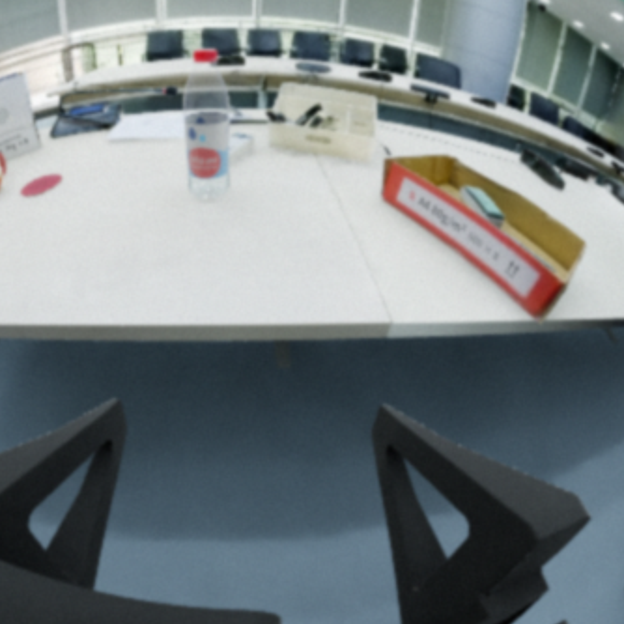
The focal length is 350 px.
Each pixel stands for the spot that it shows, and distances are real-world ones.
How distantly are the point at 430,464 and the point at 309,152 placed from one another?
70.9 cm

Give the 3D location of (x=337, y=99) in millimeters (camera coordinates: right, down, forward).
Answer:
(80, -499, 724)

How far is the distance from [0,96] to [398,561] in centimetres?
100.2

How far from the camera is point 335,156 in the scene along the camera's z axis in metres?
0.682

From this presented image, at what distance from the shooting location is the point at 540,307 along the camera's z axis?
1.353ft

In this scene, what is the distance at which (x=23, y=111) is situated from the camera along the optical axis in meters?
0.529

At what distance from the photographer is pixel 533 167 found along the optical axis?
981mm

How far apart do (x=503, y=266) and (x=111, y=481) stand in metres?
0.499

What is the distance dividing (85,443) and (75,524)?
2.9 cm

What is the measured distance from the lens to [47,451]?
0.057m

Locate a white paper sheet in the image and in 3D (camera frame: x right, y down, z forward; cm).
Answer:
(169, 129), at (-32.2, -43.8, 69.7)

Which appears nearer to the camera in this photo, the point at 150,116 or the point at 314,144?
the point at 314,144

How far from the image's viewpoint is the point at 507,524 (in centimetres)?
5.2

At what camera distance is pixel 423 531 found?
91 millimetres

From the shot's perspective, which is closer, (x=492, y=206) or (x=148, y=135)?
(x=492, y=206)

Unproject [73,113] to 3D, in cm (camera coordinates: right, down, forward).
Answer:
(-64.1, -57.5, 69.8)

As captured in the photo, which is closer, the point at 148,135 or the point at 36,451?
the point at 36,451

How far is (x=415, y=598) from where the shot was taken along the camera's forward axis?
73mm

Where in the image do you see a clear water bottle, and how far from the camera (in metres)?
(210, 178), 0.467 metres
